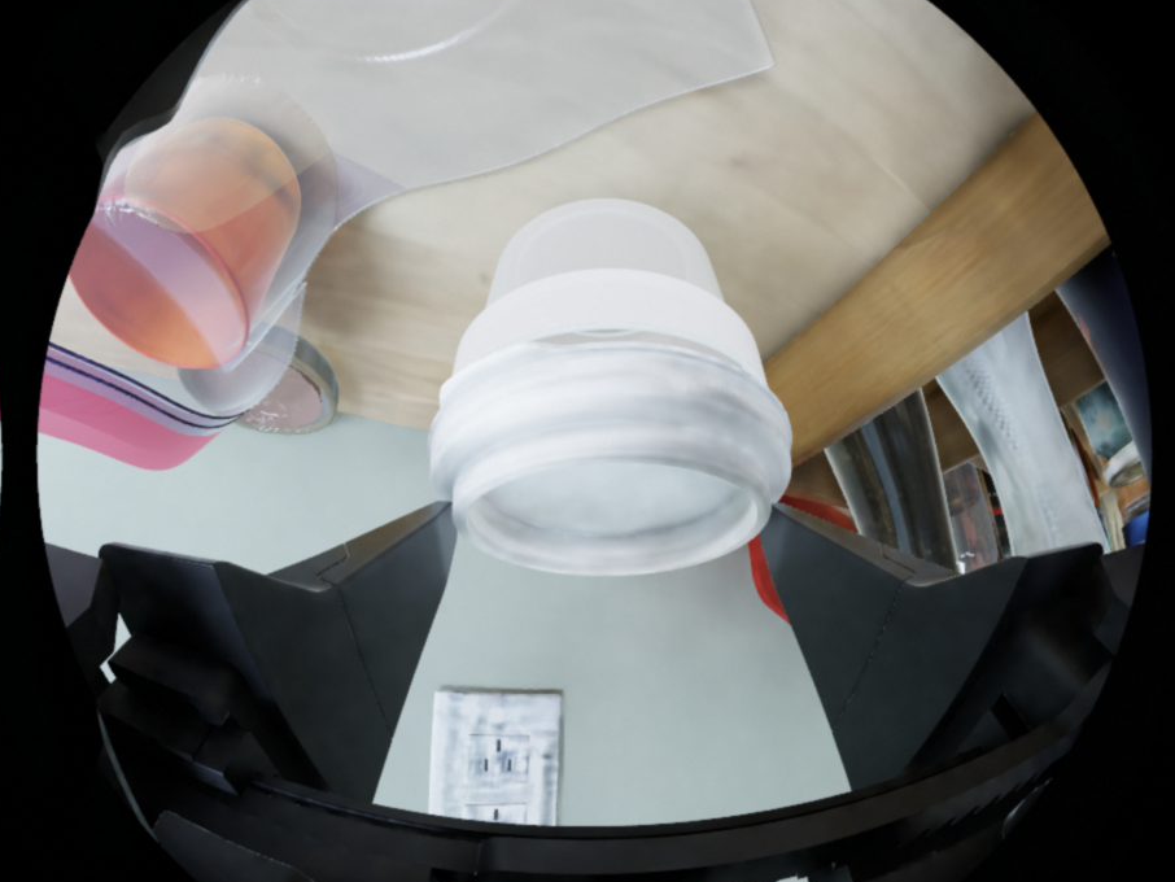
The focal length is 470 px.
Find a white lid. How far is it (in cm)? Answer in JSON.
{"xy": [646, 420], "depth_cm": 8.2}
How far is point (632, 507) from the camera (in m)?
0.13
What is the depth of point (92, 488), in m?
0.17
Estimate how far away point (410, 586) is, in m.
0.09
